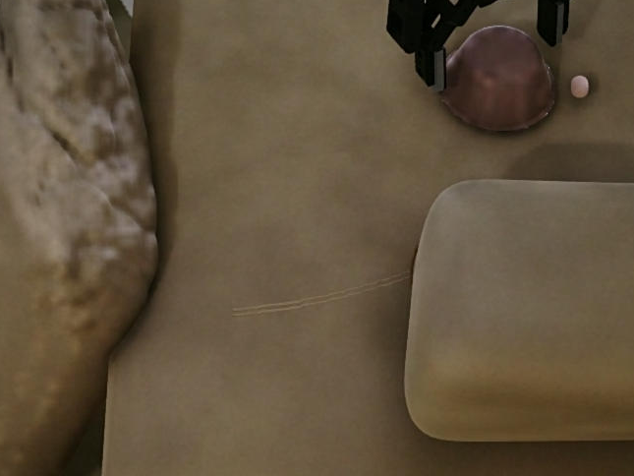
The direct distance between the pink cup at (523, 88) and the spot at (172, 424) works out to 33.0 cm.
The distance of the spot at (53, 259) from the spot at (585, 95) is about 40.5 cm.
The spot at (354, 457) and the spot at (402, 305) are 10.7 cm apart.
